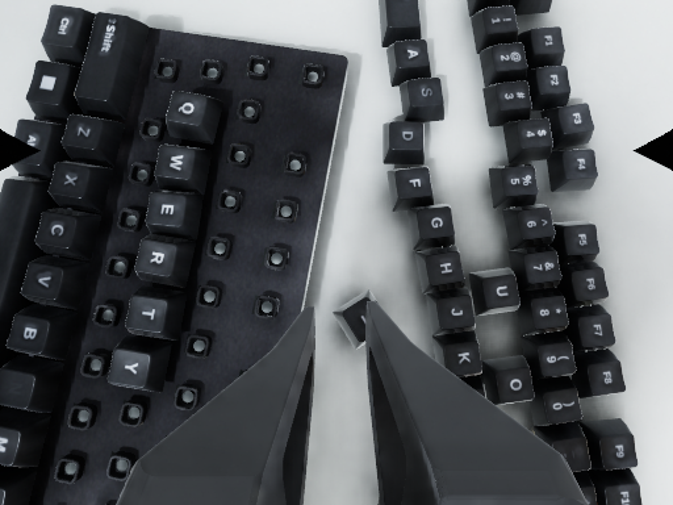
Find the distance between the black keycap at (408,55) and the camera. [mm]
167 mm
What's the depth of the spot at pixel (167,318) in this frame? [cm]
14.0 cm
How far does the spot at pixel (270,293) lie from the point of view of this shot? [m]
0.152 m
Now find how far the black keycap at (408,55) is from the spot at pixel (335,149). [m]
0.050 m
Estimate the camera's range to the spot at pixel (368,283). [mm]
170 mm
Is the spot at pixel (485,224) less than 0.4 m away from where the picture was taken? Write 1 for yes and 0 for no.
1
